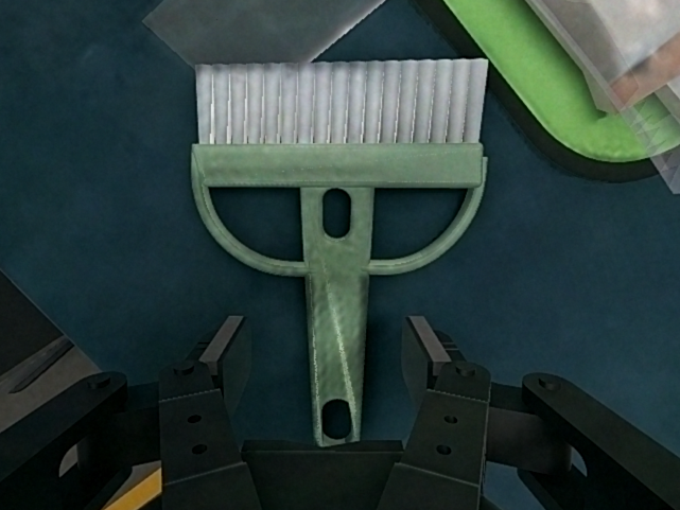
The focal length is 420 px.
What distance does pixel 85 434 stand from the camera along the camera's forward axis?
9.1 cm

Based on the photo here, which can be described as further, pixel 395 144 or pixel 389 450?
pixel 395 144

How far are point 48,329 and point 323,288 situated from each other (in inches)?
13.67

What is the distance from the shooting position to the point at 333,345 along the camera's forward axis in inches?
6.63

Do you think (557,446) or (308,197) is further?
(308,197)

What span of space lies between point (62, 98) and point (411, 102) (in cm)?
13.2

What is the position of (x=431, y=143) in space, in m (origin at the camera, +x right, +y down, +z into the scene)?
(0.033, -0.041, 0.149)

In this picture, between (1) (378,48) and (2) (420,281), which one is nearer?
(1) (378,48)

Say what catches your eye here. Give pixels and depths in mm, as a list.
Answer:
- light green brush [416,101]: 147 mm

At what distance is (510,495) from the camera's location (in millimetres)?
195

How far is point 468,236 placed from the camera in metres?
0.168

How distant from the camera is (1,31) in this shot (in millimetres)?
148

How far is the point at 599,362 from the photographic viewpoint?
181 mm

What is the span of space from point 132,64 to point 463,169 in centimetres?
12.9

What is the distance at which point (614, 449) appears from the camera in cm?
8.3

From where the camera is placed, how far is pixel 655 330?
17.8 cm

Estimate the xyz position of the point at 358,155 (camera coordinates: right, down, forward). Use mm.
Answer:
(6, -36, 148)

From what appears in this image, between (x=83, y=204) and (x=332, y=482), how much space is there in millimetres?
146
